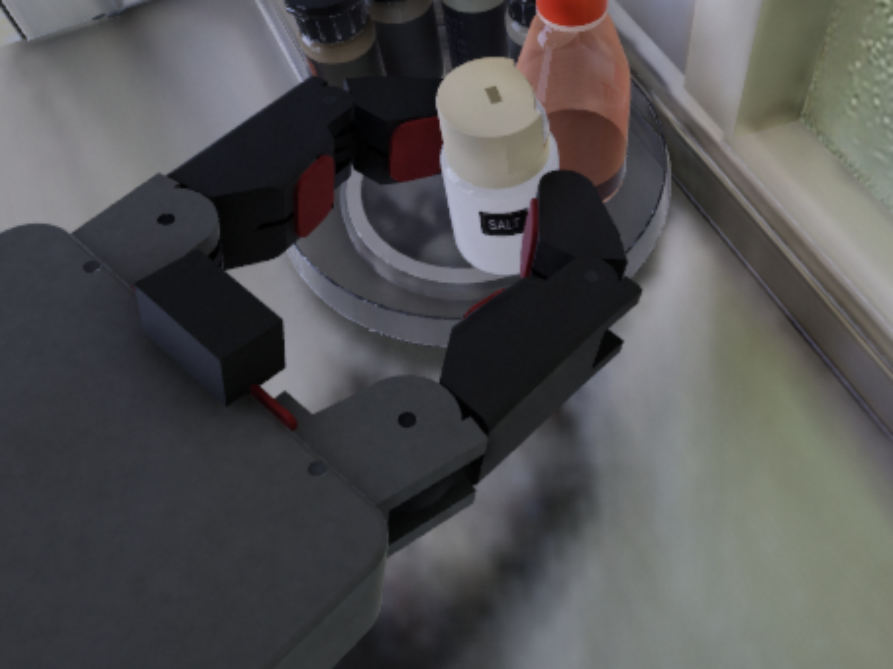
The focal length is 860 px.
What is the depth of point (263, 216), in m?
0.342
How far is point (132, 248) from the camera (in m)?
0.298
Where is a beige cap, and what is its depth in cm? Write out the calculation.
Pixel: (495, 120)
Edges: (468, 62), (511, 186)
Span in pixels = sqrt((511 - 468)^2 + (186 - 62)^2) = 131 px
Physical span: about 5.6 cm
Depth = focal length * physical span / span in pixels = 860 * 5.6 / 131 = 36.8 cm
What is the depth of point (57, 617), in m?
0.210
